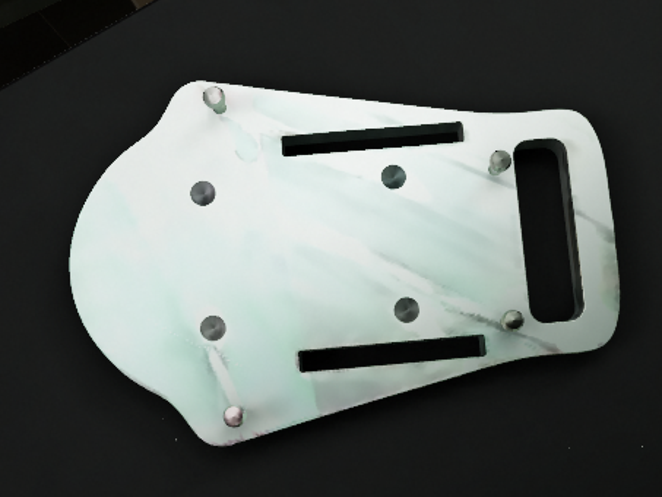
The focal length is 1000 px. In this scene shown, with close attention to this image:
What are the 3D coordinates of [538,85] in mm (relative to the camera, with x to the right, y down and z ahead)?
(114, -90, 545)

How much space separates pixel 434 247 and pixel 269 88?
129 millimetres

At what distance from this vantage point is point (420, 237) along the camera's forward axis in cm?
51.3

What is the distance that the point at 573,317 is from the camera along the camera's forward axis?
1.706 ft

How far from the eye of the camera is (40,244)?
1.778 ft

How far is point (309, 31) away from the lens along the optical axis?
0.552 m

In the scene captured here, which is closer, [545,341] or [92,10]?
[545,341]

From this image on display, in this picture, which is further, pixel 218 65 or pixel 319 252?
pixel 218 65

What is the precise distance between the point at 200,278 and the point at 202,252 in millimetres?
14

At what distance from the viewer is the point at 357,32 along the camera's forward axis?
55.1 centimetres

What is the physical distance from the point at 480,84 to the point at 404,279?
0.121m

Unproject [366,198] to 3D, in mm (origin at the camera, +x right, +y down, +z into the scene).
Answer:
(18, -26, 517)

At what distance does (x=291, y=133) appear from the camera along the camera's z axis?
20.55 inches

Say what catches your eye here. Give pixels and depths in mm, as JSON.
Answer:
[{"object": "white board", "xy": [195, 278], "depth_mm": 514}]

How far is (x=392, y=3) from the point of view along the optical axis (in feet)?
1.813

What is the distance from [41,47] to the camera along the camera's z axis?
1.196 metres

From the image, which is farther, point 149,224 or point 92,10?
point 92,10

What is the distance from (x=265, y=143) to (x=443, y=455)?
18.8cm
